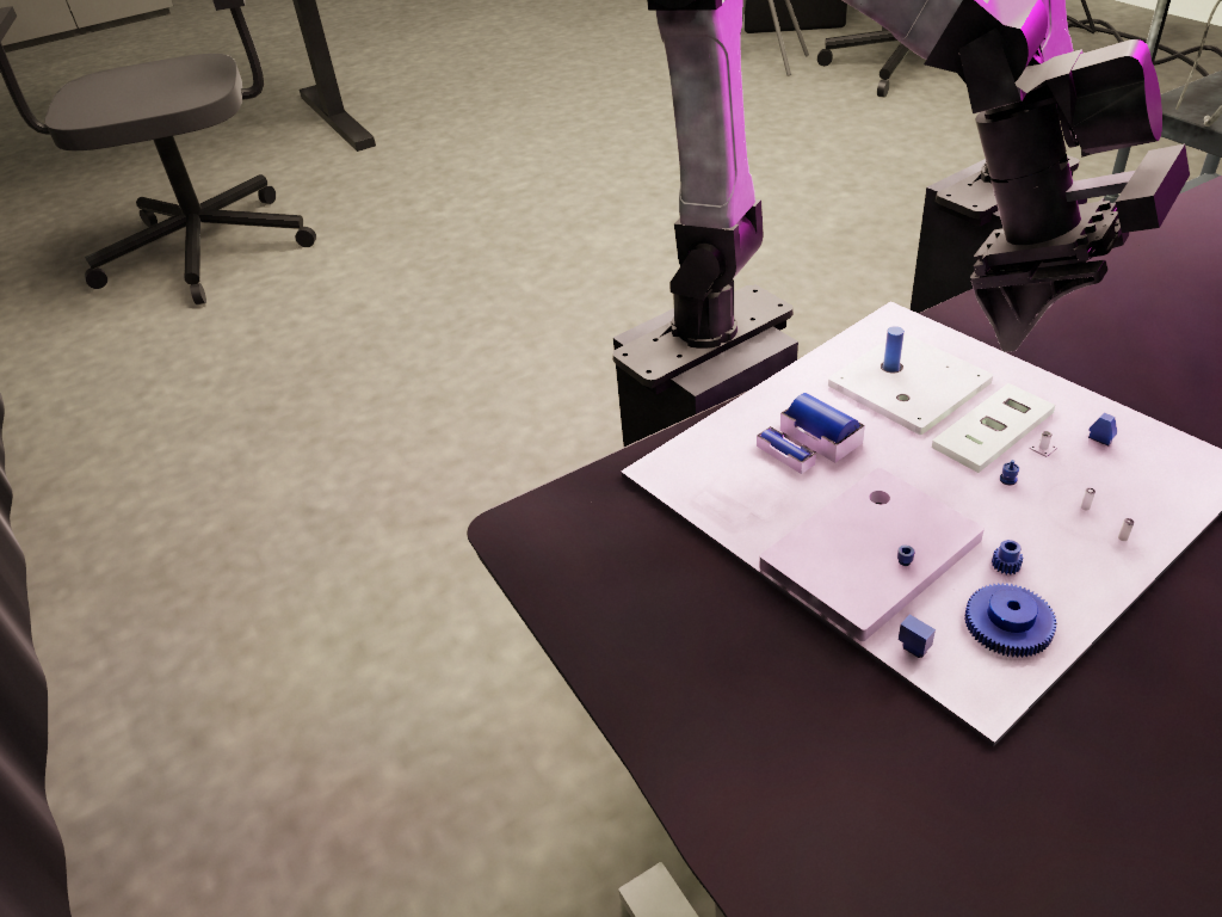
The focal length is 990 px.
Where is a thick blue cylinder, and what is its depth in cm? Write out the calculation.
Pixel: (807, 416)
Opposite edges: (791, 404), (848, 434)
Size in pixels = √((848 - 791)² + (434 - 404)²) = 64 px
Physical size ≈ 5.9 cm
Depth = focal length × physical size / size in pixels = 990 × 5.9 / 64 = 91.3 cm
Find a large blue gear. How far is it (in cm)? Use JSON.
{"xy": [1024, 616], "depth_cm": 70.7}
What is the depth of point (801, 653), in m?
0.73
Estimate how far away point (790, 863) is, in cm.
61.3
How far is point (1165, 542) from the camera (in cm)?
77.6
